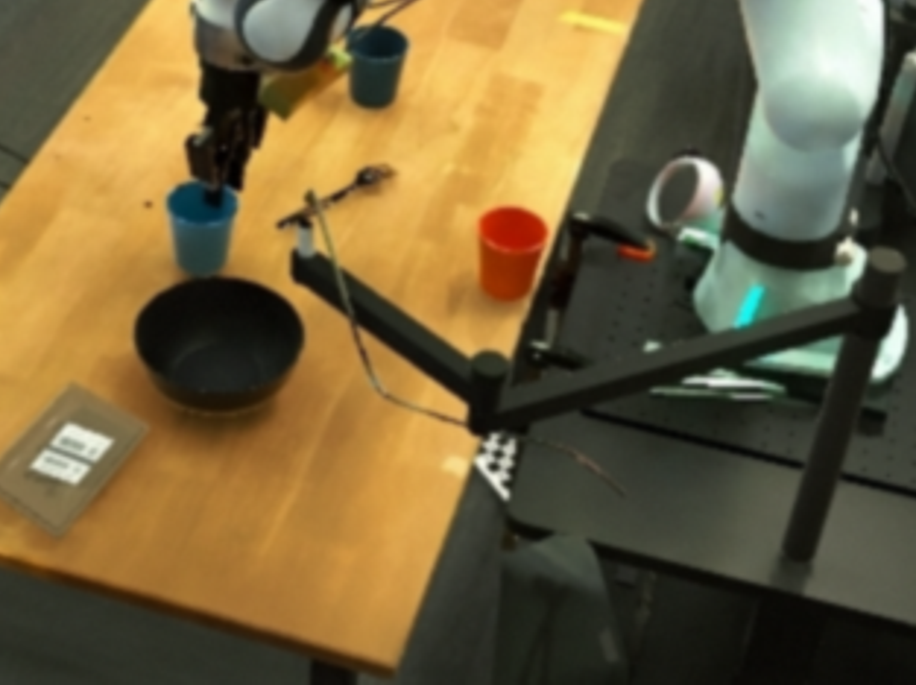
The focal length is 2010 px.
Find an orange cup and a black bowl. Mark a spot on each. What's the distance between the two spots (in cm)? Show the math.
Orange cup: pixel (498, 273), depth: about 216.3 cm
Black bowl: pixel (226, 332), depth: about 210.2 cm
Gap across the image: about 29.3 cm
Depth gap = 216.3 - 210.2 = 6.1 cm
Total distance = sqrt(gap across the image^2 + depth gap^2) = sqrt(29.3^2 + 6.1^2) = 29.9 cm
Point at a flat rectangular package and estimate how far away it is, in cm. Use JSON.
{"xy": [48, 461], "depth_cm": 192.6}
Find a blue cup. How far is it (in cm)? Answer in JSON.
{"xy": [197, 253], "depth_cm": 215.4}
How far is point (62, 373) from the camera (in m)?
2.053
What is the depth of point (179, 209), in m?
2.186
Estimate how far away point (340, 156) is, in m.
2.375
